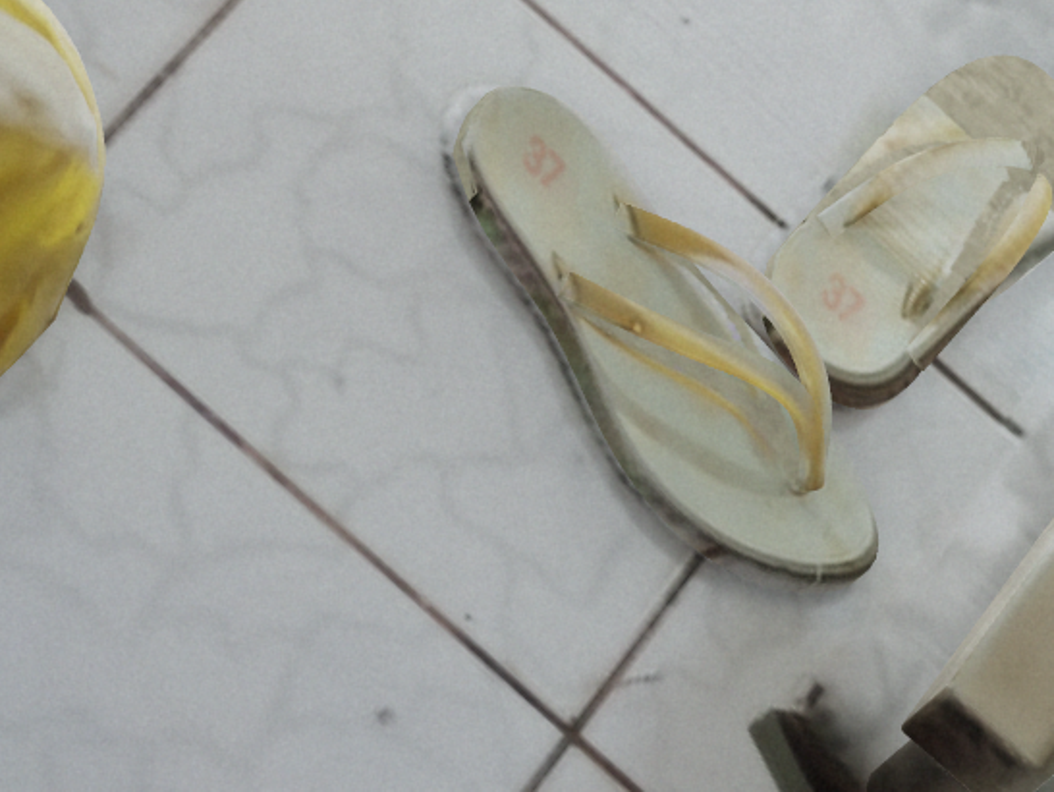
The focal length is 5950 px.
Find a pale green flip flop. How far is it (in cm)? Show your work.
Location: (661, 377)
Edges: (535, 88), (826, 590)
Span in pixels = sqrt((826 - 535)**2 + (590 - 88)**2) = 580 px
True span ~ 26.0 cm
Depth = focal length * true span / span in pixels = 5950 * 26.0 / 580 = 266.7 cm
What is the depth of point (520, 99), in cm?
265.2
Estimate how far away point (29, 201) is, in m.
2.399
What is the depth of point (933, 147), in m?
2.716
